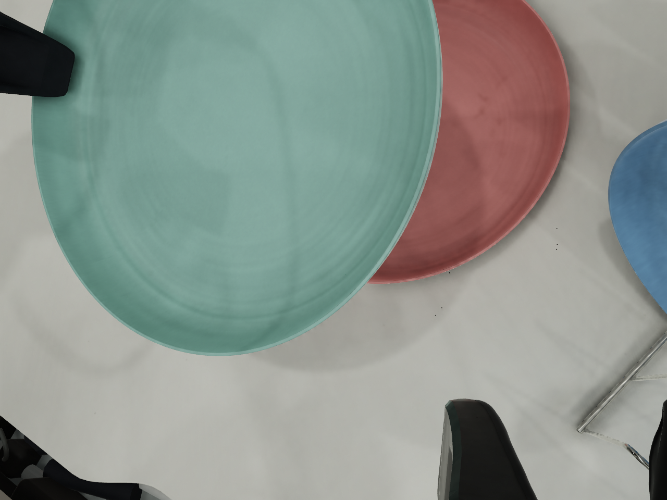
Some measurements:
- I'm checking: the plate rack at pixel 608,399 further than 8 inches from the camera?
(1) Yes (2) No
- (1) Yes
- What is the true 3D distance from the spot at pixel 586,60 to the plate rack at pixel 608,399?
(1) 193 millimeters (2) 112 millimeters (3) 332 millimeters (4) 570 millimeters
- (1) 193 millimeters
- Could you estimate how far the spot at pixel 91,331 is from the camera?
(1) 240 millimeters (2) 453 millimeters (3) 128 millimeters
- (2) 453 millimeters
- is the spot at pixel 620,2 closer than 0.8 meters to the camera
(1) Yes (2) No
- (1) Yes
